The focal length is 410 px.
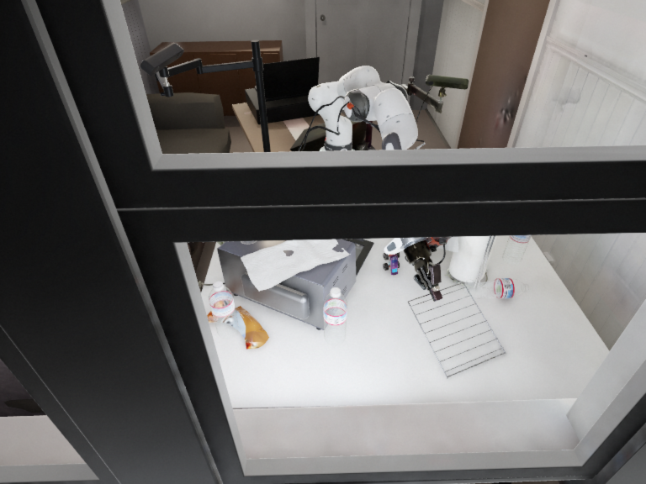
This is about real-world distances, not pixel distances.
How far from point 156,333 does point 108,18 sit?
1.178 ft

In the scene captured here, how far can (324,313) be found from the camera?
1.102 meters

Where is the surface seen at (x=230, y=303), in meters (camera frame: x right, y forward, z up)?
(-0.252, 1.109, -0.168)

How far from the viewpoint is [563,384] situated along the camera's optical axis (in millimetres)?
1065

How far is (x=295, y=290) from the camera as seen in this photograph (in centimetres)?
113.7

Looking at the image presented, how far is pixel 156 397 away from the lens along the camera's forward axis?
24.05 inches

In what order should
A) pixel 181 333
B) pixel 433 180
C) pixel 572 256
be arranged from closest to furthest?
pixel 433 180, pixel 181 333, pixel 572 256

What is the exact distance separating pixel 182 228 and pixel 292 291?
707 millimetres

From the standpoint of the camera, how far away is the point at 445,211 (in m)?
0.432

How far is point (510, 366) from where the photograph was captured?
1.108 metres

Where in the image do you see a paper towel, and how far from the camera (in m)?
[256,263], 1.139 m

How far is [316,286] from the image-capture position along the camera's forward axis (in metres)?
1.087

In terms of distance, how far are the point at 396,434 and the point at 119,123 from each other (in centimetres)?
85.7

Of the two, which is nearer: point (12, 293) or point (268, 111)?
point (12, 293)

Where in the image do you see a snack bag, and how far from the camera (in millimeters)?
[251,339], 1169 millimeters

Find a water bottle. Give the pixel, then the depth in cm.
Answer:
(332, 310), 106.9 cm

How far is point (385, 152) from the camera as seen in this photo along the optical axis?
0.418 m

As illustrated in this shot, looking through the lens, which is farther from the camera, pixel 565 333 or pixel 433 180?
pixel 565 333

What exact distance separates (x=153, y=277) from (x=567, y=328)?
1197mm

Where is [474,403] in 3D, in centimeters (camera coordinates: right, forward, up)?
(36.7, 98.6, -39.1)
